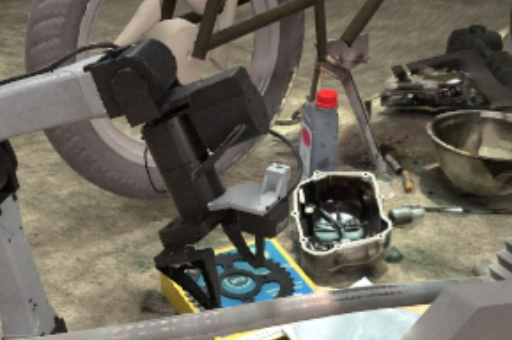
[request] How wide is the engine cover?
[reply] ~0.17m
[request] Let me know the depth of the metal bowl.
[reply] ~1.53m
